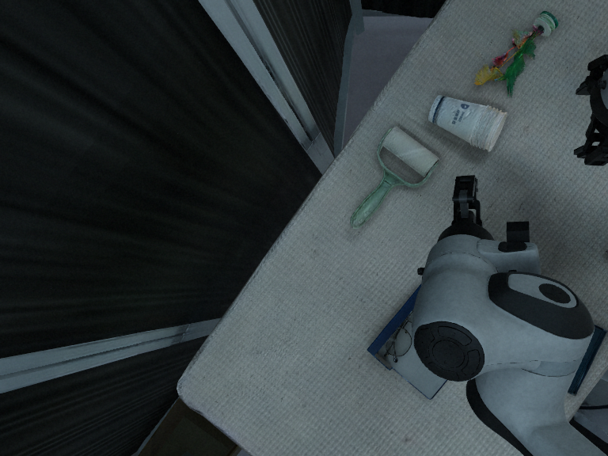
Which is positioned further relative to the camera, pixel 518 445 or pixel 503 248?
pixel 503 248

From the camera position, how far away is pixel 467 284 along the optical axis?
2.065 ft

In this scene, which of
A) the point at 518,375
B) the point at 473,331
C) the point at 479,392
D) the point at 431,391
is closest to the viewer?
the point at 473,331

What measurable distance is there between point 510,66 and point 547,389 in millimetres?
683

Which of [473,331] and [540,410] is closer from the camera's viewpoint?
[473,331]

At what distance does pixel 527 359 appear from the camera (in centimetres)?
59.8

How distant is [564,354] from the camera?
596 mm

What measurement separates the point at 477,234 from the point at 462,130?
386mm

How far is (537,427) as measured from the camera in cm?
63.2

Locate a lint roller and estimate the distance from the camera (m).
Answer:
(425, 161), 1.092 m

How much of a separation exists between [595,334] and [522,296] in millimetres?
543

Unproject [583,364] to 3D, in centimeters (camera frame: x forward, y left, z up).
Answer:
(104.8, -48.3, -23.5)

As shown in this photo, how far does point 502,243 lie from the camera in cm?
70.6

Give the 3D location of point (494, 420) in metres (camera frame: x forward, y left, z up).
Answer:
(0.656, -0.205, -0.208)

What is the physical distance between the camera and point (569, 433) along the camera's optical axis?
0.625 metres

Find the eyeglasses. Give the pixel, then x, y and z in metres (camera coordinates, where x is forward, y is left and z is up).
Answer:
(399, 339), at (1.087, -0.171, -0.199)

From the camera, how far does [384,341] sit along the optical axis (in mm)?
1077

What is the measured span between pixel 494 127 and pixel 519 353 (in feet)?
1.825

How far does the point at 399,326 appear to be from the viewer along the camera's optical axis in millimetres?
1101
